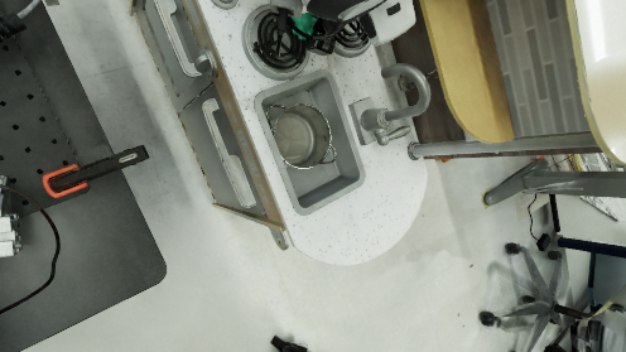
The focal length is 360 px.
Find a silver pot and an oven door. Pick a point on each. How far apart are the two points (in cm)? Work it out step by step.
Silver pot: at (294, 131), depth ≈ 77.1 cm
Oven door: at (164, 8), depth ≈ 69.9 cm
Gap across the image ≈ 33.7 cm
Depth gap = 77.1 − 69.9 = 7.2 cm
Total distance = √(gap across the image² + depth gap²) = √(33.7² + 7.2²) = 34.5 cm
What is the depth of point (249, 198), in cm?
80.0
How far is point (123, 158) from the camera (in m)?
0.398
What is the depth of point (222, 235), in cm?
122.2
